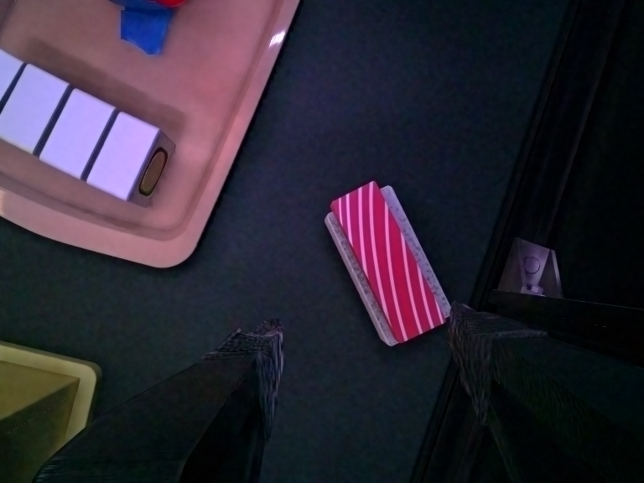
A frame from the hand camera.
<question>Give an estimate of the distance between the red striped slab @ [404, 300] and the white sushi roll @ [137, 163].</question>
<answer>14 centimetres.</answer>
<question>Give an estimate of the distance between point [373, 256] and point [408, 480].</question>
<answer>12 centimetres.</answer>
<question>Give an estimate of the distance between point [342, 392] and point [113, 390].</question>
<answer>12 centimetres.</answer>
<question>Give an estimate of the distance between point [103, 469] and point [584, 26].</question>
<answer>30 centimetres.</answer>
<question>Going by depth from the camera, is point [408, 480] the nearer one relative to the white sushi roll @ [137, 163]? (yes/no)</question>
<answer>No.</answer>
